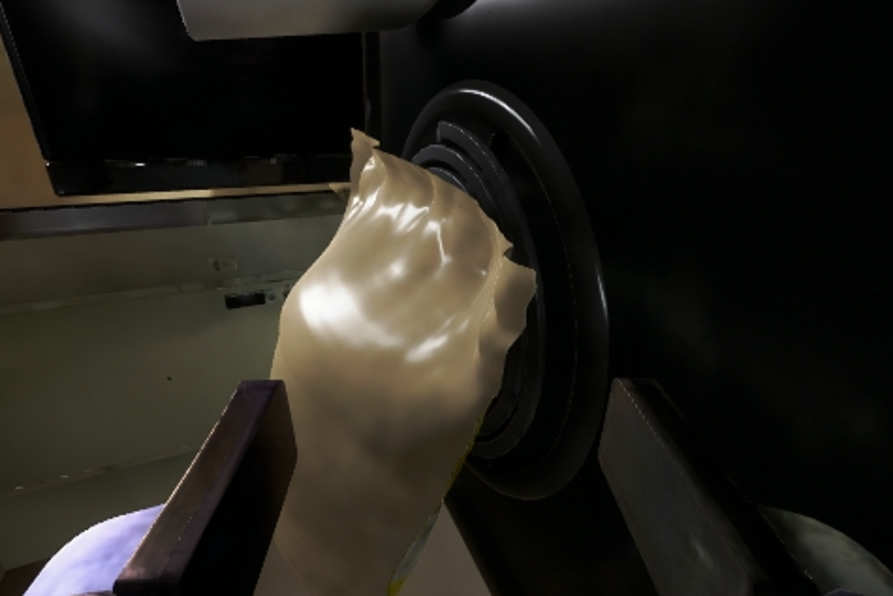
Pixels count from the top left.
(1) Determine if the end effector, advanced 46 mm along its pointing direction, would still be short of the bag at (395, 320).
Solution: Yep.
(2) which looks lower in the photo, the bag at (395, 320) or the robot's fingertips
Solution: In the photo, the robot's fingertips appear lower than the bag at (395, 320).
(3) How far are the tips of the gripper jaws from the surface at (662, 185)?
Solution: Estimated at 86 mm.
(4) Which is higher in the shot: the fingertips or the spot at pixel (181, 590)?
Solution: In the shot, the fingertips appear higher than the spot at pixel (181, 590).
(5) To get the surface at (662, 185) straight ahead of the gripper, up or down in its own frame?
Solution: In the tool frame, pointing straight at the surface at (662, 185) requires the gripper to move up.
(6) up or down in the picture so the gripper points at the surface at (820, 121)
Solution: Needs to go up.
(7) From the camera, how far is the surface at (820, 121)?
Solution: Close to 83 mm.
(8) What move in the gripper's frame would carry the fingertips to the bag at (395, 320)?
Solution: It's 17 mm left, 25 mm down and 78 mm forward in the gripper's frame.
